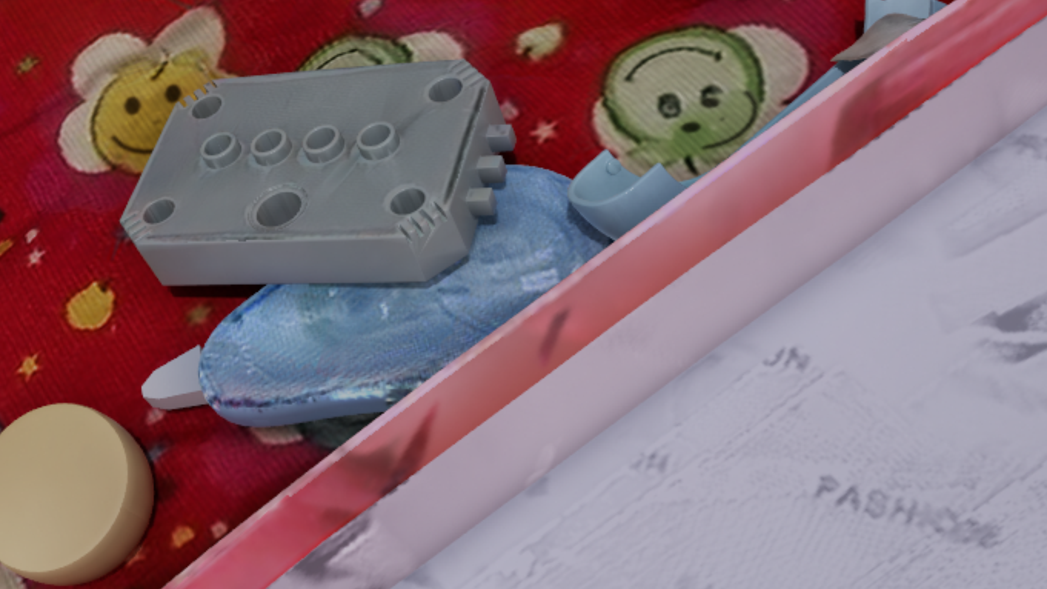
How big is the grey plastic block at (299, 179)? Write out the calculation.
True span ~ 6.7 cm
Opposite edges: (134, 191), (505, 166)
Apparent span = sqrt((505 - 134)**2 + (191 - 166)**2) = 372 px
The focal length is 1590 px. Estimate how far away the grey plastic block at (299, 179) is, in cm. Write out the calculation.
Depth = focal length * true span / apparent span = 1590 * 6.7 / 372 = 28.6 cm
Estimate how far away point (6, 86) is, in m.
0.328
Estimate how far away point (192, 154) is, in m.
0.287
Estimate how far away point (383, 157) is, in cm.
26.7
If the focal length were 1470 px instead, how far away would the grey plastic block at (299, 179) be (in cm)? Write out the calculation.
Depth = focal length * true span / apparent span = 1470 * 6.7 / 372 = 26.5 cm
